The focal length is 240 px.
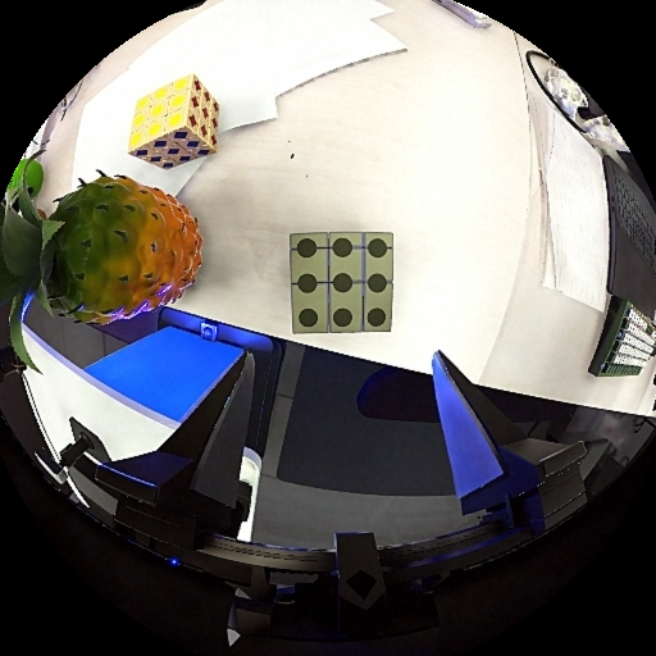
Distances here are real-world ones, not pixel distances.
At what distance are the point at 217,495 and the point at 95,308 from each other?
4.47 inches

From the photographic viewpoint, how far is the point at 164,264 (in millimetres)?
122

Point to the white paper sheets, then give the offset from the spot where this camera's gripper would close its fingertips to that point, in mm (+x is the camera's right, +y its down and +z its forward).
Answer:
[577,255], offset (292, -103, 57)

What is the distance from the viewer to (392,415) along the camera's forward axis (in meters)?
0.54

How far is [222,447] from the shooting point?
0.07m

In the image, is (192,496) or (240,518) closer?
(192,496)

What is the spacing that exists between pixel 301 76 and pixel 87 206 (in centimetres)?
20.5

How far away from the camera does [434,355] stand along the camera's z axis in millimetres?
107

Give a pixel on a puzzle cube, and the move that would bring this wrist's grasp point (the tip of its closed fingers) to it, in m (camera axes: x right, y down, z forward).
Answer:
(361, 281), offset (0.012, -0.041, 0.018)

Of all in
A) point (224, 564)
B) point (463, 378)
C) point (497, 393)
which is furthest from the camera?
point (497, 393)

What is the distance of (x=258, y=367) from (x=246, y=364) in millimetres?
801

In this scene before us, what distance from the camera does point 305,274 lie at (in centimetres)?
12.9

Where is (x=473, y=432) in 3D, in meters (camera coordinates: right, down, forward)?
(0.054, 0.039, 0.072)

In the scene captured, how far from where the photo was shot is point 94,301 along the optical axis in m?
0.08

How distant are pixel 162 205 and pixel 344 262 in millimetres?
119

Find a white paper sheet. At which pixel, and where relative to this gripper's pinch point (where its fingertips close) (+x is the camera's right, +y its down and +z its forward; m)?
(294, 58), offset (-0.039, -0.273, 0.012)

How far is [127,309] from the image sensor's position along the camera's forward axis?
0.11m

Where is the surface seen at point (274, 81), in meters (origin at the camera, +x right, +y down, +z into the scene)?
(-0.049, -0.225, 0.134)

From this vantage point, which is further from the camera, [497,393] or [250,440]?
[250,440]

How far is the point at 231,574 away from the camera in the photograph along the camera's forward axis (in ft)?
0.14

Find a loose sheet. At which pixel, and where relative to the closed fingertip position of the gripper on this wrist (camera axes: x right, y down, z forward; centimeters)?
(327,63), offset (-0.7, -26.2, 1.5)
